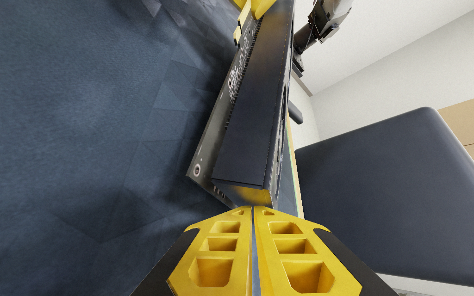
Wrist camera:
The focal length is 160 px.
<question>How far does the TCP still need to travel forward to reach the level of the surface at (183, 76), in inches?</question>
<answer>3.7 in.</answer>
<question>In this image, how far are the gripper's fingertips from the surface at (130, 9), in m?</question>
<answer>0.190 m.</answer>
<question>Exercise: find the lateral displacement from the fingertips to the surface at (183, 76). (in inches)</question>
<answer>Left 2.5 in.</answer>
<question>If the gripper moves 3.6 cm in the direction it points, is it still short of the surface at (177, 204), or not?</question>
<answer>No.</answer>
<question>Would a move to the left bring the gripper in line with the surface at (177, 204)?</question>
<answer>Yes.</answer>
